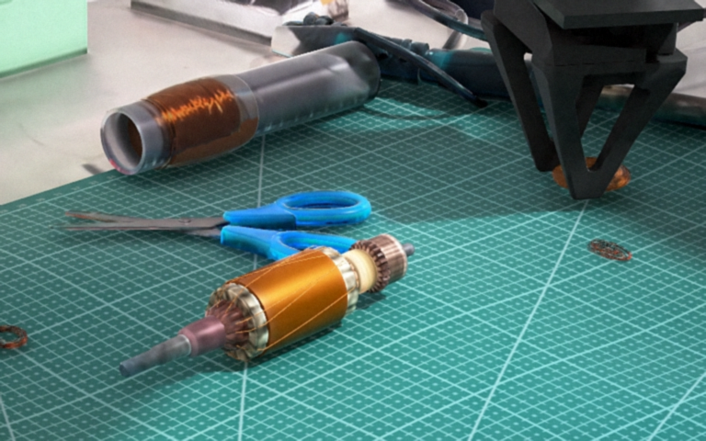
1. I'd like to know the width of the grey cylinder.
32mm
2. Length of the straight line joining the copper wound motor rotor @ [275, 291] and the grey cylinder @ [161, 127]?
188mm
